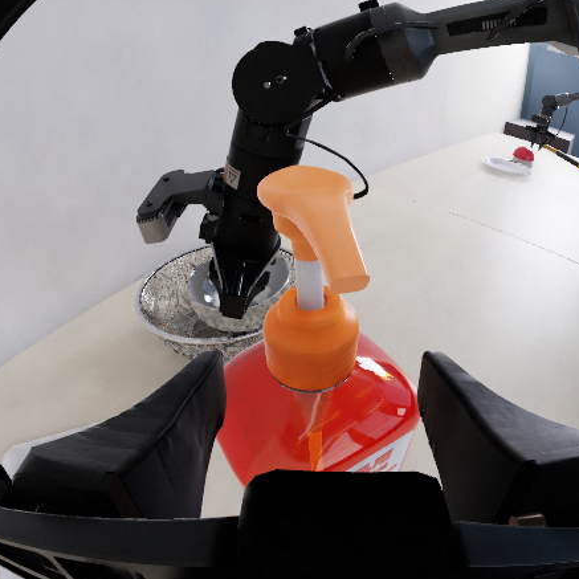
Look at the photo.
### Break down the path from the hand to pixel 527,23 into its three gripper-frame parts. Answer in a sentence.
Along the gripper's own axes, pixel 527,23 is offset from the fingertips by 119 mm right, 163 mm up and 97 mm forward.

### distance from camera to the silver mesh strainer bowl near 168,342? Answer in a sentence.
From the viewpoint of this photo, the silver mesh strainer bowl near 168,342 is 365 mm away.

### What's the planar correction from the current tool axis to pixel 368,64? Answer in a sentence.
For the TCP to aim directly at pixel 368,64, the required in-plane correction is 27 mm right and 128 mm up.

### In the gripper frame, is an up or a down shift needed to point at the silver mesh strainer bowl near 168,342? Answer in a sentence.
In the tool frame, the vertical direction toward the silver mesh strainer bowl near 168,342 is down.

